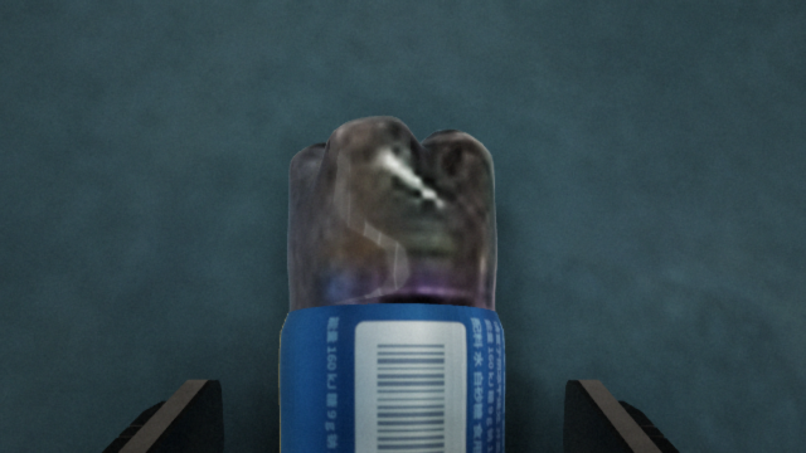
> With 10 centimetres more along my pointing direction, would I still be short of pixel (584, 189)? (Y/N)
N
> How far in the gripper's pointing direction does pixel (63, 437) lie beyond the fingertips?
Approx. 1.9 centimetres
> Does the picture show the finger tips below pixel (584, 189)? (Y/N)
Y
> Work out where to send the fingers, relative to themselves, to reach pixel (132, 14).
Left: 10.4 centimetres / up: 11.9 centimetres / forward: 8.4 centimetres
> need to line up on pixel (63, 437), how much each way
Left: 10.2 centimetres / down: 2.2 centimetres
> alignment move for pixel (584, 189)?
Right: 6.7 centimetres / up: 5.2 centimetres
